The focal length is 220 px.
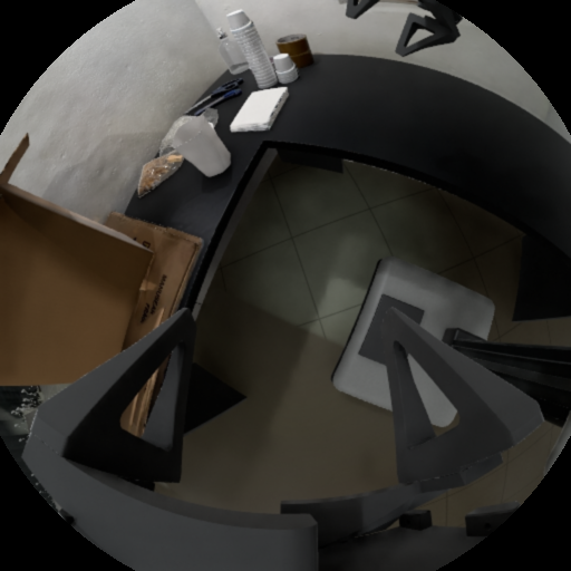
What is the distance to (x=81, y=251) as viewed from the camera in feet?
0.77

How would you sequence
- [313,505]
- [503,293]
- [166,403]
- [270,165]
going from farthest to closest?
[270,165] > [503,293] > [166,403] > [313,505]

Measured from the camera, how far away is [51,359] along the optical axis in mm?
211

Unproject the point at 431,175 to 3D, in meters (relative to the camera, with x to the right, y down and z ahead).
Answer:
(0.229, -0.173, 0.268)

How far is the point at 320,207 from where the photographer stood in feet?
3.14

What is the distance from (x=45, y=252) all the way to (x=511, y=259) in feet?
4.84

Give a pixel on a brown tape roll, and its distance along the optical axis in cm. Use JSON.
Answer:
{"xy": [288, 44], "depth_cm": 31.8}

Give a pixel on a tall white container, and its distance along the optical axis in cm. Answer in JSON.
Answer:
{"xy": [200, 148], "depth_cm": 30.6}

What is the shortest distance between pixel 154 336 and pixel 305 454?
1.03 metres

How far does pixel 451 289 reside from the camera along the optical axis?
572mm

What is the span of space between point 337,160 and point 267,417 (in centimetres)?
119.0

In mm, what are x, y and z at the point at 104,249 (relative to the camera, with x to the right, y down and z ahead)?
(-292, -58, 271)

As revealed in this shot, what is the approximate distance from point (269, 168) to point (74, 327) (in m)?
1.12

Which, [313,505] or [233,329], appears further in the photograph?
[233,329]

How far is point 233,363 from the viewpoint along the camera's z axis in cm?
94.7

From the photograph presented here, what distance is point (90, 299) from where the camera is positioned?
27.3cm

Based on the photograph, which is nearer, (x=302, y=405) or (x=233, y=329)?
(x=302, y=405)

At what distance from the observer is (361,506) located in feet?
0.15

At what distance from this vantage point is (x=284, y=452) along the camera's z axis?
805mm
